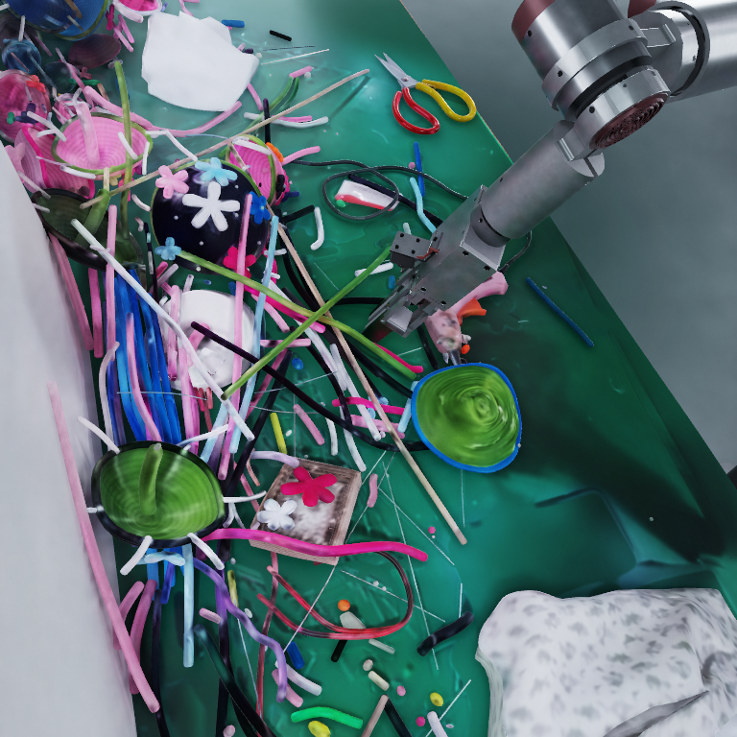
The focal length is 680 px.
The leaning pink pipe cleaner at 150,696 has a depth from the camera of 535 millimeters.
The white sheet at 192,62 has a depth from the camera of 1004 millimeters.
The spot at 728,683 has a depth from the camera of 548 millimeters.
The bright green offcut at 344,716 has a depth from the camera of 545 millimeters.
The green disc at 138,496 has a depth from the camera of 600 millimeters.
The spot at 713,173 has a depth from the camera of 2050 millimeters.
